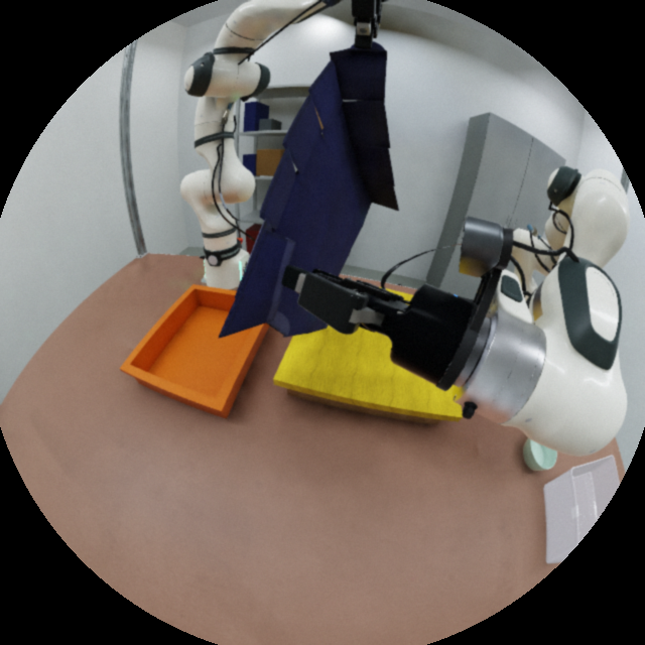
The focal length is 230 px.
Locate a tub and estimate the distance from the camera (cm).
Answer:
(194, 321), 62.5 cm

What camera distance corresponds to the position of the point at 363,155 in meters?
0.319

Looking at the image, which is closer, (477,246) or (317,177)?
(477,246)

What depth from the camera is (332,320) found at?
15.8 centimetres

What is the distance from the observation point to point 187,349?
0.546 meters

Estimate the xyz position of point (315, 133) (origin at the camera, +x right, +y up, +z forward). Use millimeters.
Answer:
(-8, 235, 224)

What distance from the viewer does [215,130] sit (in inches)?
16.14

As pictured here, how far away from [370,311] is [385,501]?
383 millimetres

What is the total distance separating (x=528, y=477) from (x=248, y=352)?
0.758 meters

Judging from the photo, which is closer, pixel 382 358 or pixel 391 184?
pixel 391 184

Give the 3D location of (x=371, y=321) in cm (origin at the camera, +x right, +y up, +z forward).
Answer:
(3.6, 0.0, 16.8)

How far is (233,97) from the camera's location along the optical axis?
0.360 meters

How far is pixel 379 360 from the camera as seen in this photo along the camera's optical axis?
19.25 inches

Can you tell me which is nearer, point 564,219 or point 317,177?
point 317,177

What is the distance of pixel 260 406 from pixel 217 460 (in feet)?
0.489

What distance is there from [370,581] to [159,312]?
88.6cm

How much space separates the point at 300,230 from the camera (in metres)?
0.308

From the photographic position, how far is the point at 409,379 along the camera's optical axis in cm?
45.5
